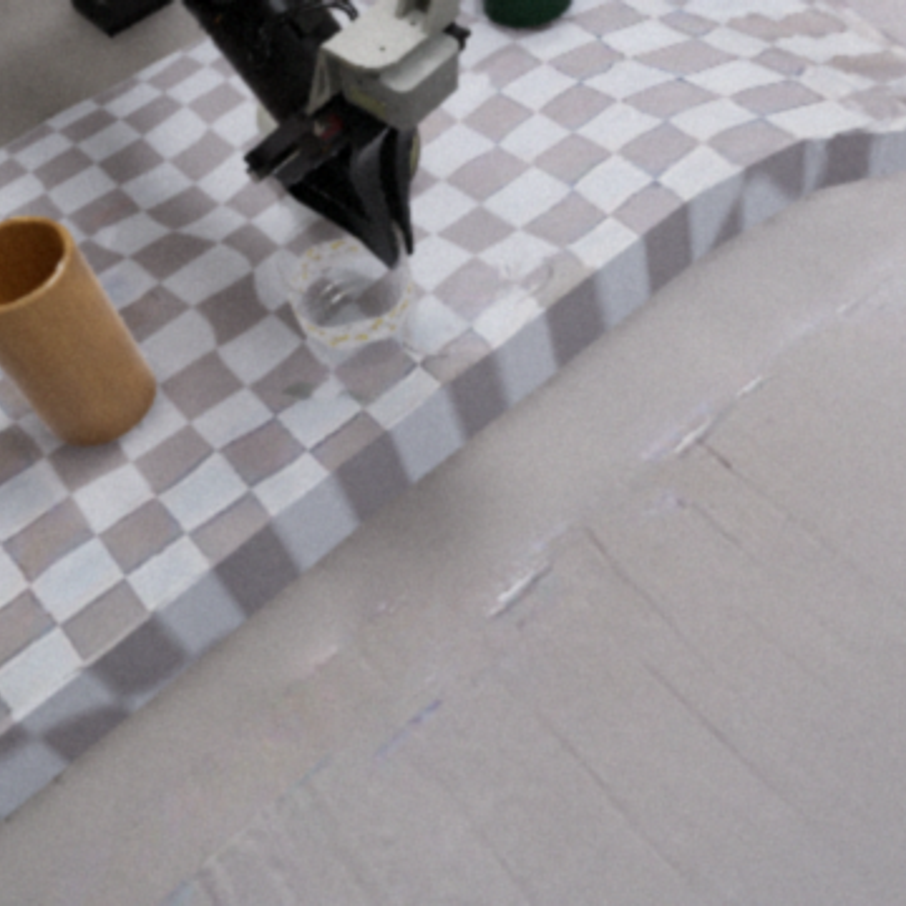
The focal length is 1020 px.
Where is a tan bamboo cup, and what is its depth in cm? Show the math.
Position in the image: (28, 278)
Edges: (2, 372), (105, 290)
Apparent size = √((105 - 2)² + (372 - 290)²) = 132 px
Real size ≈ 7.0 cm
Distance from the camera = focal length × real size / apparent size = 1020 × 7.0 / 132 = 54.1 cm
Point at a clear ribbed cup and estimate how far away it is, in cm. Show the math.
Position in the image: (376, 300)
Edges: (289, 303), (412, 274)
Apparent size = √((412 - 289)² + (303 - 274)²) = 126 px
Real size ≈ 7.2 cm
Distance from the camera = focal length × real size / apparent size = 1020 × 7.2 / 126 = 58.3 cm
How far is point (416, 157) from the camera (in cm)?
68.1
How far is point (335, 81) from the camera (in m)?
0.463
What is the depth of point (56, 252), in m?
0.566
